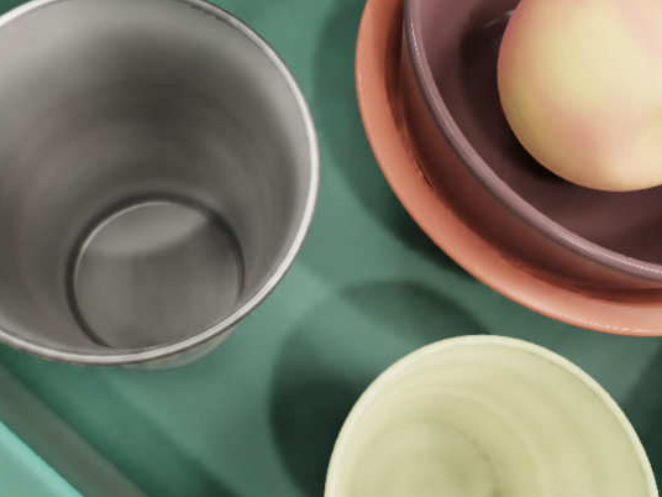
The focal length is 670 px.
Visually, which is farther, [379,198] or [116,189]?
[379,198]

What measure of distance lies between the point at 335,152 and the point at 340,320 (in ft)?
0.20

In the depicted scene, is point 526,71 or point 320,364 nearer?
point 526,71

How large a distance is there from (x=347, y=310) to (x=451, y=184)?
63mm

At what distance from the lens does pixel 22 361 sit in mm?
206

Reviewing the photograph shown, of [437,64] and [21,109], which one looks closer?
[21,109]

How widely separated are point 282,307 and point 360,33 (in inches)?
3.57

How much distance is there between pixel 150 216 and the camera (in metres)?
0.22

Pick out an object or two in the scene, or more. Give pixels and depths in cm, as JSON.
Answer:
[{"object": "grey cup", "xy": [42, 234], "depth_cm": 18.3}]

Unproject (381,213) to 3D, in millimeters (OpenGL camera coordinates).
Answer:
(18, 13, -240)

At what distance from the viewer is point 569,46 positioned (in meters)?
0.18

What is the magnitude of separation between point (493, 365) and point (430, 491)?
0.06m

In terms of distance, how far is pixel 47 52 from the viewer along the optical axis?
14.8 cm

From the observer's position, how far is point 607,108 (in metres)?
0.18

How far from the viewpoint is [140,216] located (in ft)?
0.73

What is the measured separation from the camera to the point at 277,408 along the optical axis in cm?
21.4

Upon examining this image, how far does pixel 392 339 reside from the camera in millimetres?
227

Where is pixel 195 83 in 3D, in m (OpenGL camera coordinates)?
(-0.033, 0.041, -0.166)
